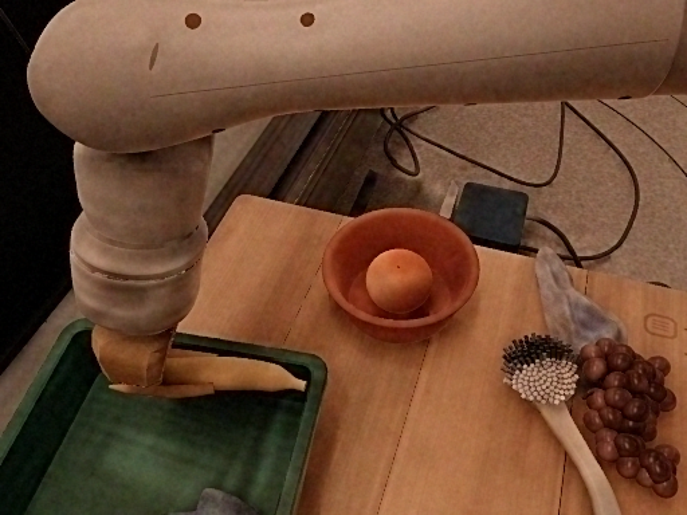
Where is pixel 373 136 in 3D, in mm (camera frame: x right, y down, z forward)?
(79, -316, 1620)

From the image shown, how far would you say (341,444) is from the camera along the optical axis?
0.595 metres

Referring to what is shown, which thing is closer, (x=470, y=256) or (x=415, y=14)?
(x=415, y=14)

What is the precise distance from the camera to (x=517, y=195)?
135.8cm

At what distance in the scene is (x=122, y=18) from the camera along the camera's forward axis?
0.291 metres

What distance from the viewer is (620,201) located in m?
1.420

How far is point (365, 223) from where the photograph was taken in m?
0.702

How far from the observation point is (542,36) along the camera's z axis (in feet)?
0.954

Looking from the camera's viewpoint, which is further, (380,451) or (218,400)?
(218,400)

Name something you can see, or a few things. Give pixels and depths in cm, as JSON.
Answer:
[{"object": "white brush", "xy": [549, 365], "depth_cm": 59.4}, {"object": "round fruit", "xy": [411, 275], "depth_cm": 64.8}, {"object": "peeled banana", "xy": [197, 370], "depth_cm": 51.4}, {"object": "dark purple grapes", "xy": [646, 397], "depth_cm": 57.9}]

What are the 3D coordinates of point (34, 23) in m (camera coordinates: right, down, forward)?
(-0.328, -0.249, 0.661)

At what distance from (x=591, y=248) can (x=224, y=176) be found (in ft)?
2.728

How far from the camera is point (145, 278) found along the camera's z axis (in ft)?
1.283

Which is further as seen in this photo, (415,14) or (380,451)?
(380,451)

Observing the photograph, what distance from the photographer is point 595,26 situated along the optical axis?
290 mm

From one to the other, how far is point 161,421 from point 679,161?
138.3cm

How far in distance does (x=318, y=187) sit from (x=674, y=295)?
0.941 metres

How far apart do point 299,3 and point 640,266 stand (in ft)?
3.894
